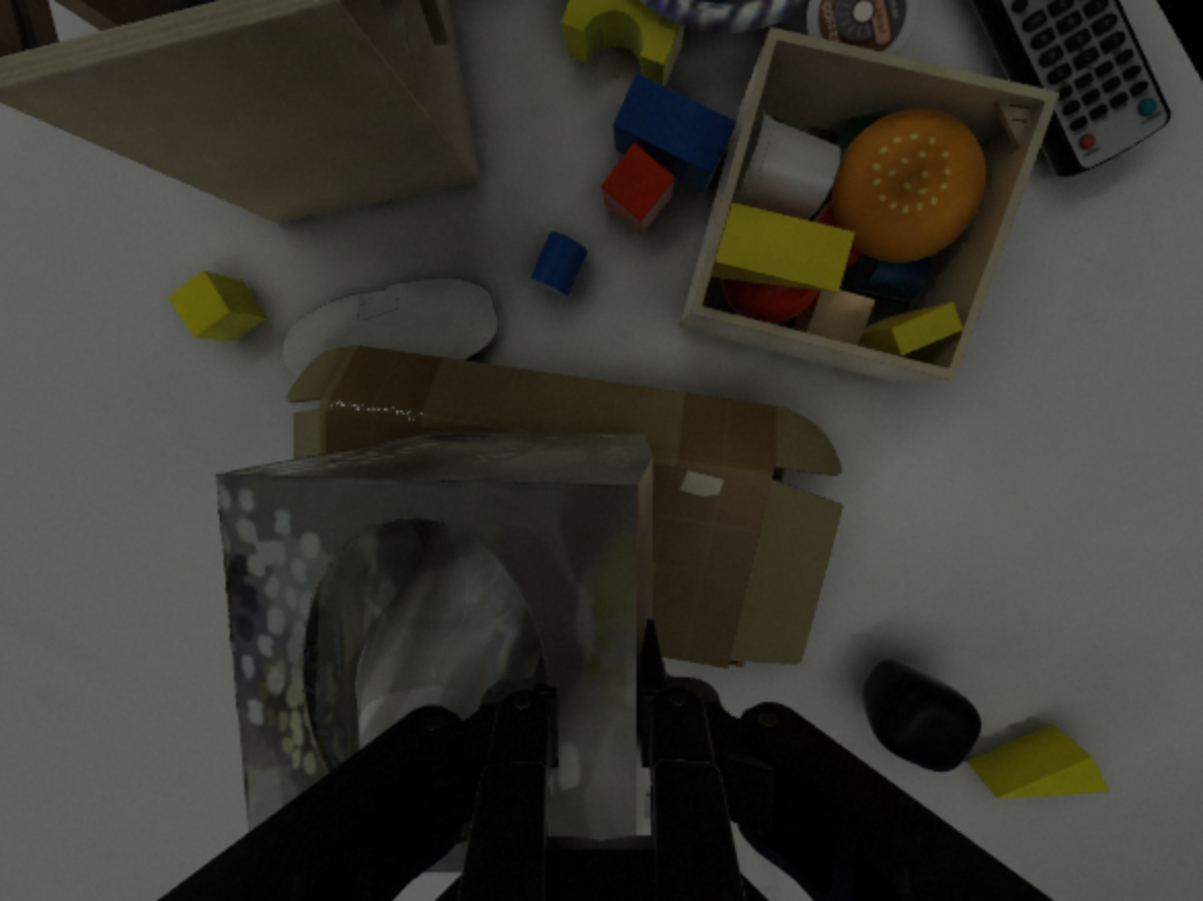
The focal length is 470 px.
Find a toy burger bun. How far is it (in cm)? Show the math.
Location: (910, 159)
Endpoints: (858, 133), (958, 233)
Size in pixels = √((958 - 858)² + (233 - 133)²) = 141 px
True size ≈ 7.0 cm
Depth = focal length · true size / size in pixels = 470 · 7.0 / 141 = 23.3 cm
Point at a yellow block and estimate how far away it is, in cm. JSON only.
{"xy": [1027, 758], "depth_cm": 29.8}
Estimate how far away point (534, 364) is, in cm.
30.6
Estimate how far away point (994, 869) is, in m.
0.071
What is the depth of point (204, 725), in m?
0.360
